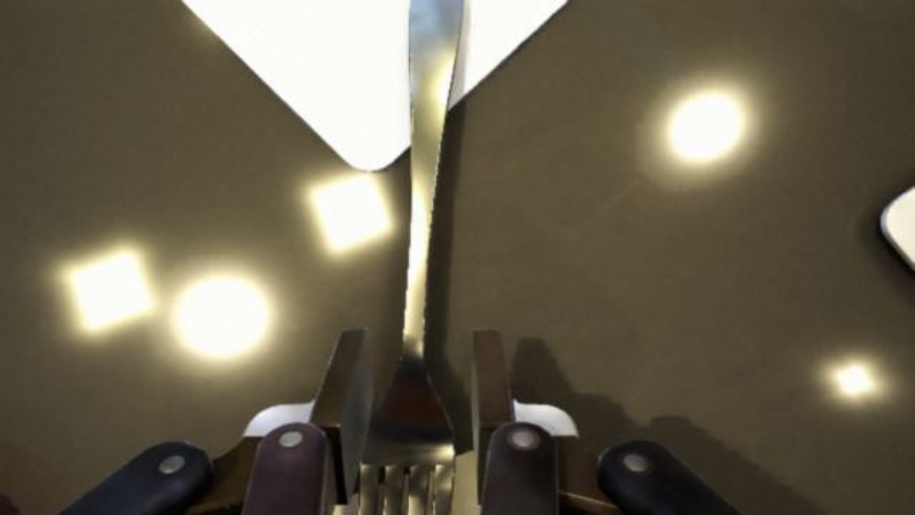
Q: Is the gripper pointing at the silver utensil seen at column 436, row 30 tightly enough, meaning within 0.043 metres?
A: No.
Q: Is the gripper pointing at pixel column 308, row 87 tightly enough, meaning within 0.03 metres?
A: No.
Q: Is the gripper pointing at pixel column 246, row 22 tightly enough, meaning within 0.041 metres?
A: No.
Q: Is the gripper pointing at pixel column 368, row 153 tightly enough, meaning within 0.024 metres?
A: No.
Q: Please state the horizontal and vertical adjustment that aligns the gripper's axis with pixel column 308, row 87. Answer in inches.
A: It's 1.5 inches left and 2.3 inches up.
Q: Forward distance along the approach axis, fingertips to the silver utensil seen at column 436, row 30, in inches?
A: Roughly 2.9 inches ahead of the tips.
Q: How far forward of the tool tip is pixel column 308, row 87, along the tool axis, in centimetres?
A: Roughly 7.0 centimetres.
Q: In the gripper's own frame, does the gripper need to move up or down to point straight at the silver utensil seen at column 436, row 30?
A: You'd move up.
